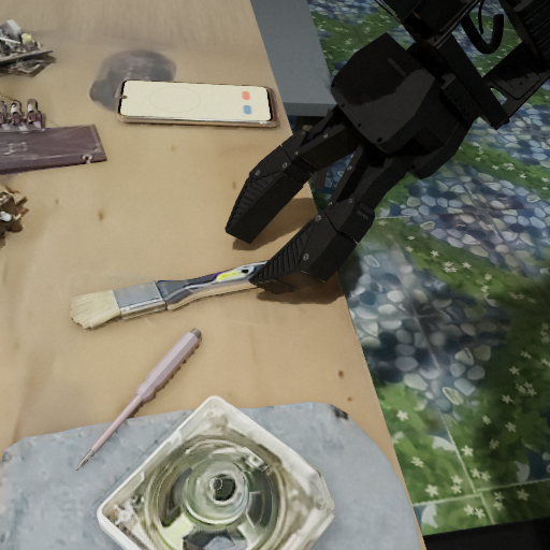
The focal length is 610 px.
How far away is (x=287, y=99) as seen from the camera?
3.774 feet

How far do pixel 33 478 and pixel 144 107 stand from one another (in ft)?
1.31

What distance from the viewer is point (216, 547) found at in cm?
32.3

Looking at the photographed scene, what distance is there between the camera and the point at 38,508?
1.115 feet

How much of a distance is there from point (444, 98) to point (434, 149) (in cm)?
3.5

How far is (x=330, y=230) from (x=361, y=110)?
0.08 metres

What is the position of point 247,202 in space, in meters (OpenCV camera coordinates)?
(-0.021, -0.055, 0.469)

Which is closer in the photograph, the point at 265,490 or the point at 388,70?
the point at 265,490

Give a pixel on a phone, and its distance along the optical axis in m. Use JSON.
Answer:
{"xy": [207, 110], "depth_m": 0.637}

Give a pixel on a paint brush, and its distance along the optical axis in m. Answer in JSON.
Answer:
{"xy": [135, 295], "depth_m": 0.449}

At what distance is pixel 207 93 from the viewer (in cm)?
66.0

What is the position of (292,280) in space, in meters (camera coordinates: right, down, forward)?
(0.012, 0.004, 0.426)

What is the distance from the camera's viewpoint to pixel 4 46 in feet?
2.17

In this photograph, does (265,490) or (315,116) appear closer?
(265,490)

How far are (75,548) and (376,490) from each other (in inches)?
6.76

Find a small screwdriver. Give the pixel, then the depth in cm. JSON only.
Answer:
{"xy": [185, 349], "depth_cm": 41.7}

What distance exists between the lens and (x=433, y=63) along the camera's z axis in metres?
0.38

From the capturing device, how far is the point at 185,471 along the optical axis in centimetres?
35.3

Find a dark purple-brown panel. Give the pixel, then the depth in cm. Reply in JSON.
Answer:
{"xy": [32, 144], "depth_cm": 57.6}

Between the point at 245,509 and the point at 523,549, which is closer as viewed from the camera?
the point at 245,509

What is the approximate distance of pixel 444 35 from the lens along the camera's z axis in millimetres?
342
